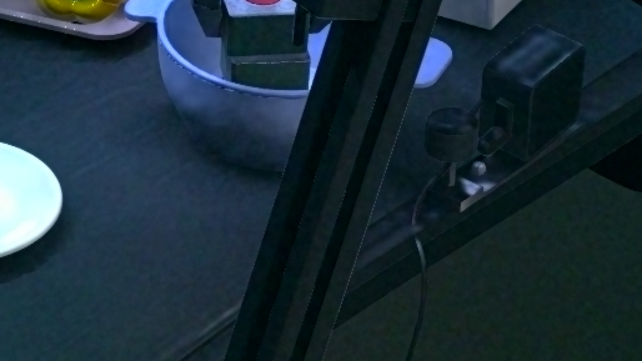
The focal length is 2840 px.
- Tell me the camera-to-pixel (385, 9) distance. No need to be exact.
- Depth: 78 centimetres.
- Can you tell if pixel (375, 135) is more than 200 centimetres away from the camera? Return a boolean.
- false
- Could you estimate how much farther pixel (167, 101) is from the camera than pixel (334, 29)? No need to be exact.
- Around 57 centimetres, I think.
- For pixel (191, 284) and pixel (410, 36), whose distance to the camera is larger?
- The farther one is pixel (191, 284).
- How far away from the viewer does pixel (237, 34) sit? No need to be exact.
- I'd estimate 129 centimetres.
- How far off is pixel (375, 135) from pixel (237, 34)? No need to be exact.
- About 49 centimetres, straight-line.
